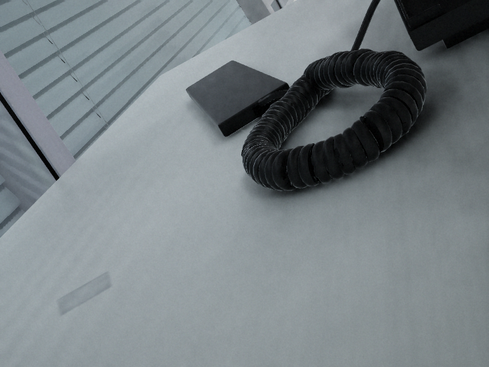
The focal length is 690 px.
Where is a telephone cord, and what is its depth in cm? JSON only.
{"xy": [358, 148], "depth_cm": 24.2}
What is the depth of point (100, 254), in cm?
32.5
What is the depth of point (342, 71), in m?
0.31
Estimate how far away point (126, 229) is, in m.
0.34
